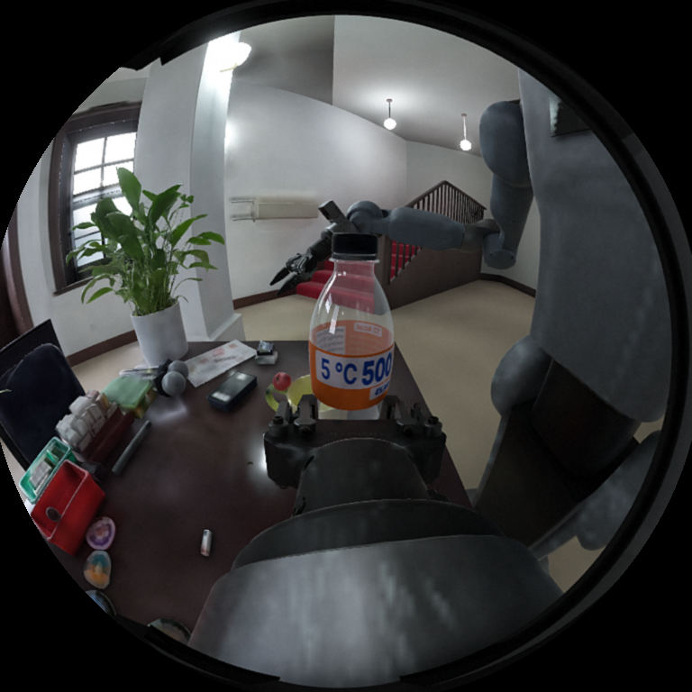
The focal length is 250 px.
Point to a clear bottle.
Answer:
(348, 388)

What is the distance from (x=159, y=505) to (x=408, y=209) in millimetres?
776

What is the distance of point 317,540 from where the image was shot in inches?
1.18

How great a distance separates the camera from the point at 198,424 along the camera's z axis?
399mm

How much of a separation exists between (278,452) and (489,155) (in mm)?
456

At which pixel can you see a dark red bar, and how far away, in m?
(115,427), 0.323 m

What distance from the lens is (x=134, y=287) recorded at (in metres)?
0.464

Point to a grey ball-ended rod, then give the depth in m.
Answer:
[165, 386], 0.428 m

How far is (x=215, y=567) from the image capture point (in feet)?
0.590

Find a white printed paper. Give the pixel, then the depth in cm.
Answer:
[205,361], 60.2 cm

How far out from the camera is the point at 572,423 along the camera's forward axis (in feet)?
0.507

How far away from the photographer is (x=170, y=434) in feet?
1.197

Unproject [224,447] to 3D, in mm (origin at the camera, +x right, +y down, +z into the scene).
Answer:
(-205, 171, 359)

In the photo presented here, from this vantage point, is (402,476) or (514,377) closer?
(402,476)

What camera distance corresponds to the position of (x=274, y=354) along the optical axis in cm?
61.4

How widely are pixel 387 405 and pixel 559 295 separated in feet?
0.555

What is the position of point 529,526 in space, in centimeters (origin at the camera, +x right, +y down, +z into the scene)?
(23.5, 23.1, 19.3)

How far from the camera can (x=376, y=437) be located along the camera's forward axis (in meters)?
0.115

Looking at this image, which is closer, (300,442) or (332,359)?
(300,442)

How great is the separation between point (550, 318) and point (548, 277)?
35mm

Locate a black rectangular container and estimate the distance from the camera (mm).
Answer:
(225,397), 444 mm

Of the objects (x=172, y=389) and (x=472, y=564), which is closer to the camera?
(x=472, y=564)

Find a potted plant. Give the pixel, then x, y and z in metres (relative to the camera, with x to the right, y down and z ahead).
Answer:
[149,321], at (-0.519, -0.065, 0.505)
